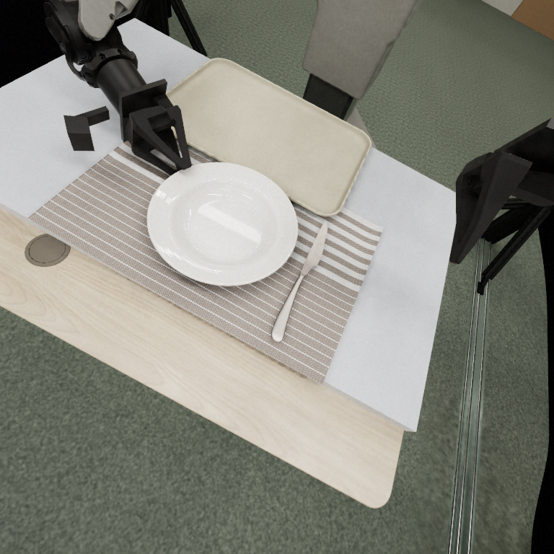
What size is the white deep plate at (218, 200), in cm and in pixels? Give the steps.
Physical size ≈ 20.9 cm
Edges: (147, 224), (297, 224)
Apparent size = 297 - 147 = 150 px
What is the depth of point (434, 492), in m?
0.990
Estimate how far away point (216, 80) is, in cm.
58.1
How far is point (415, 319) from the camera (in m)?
0.449
